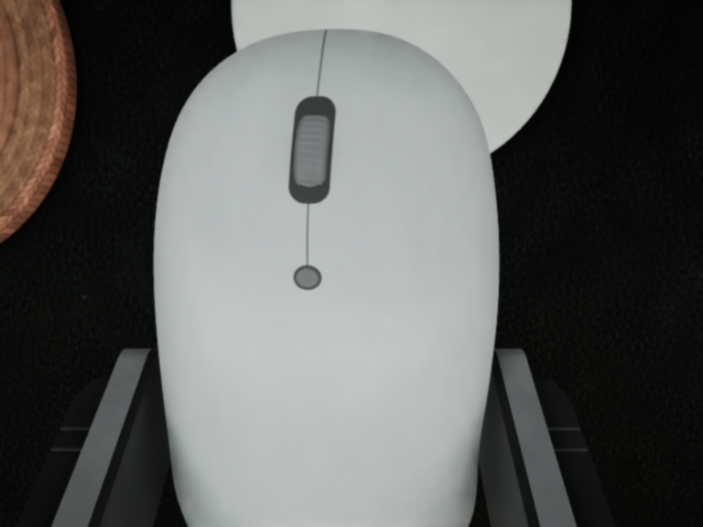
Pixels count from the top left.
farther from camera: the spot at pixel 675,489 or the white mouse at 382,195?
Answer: The spot at pixel 675,489 is further.
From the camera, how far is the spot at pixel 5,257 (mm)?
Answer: 249 mm from the camera.
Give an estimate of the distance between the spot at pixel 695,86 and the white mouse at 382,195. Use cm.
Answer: The distance is about 19.7 cm.
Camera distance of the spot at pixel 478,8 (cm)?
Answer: Roughly 23.1 cm from the viewpoint.
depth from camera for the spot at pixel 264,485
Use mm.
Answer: 98 mm, roughly.
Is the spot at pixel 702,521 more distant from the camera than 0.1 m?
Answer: yes
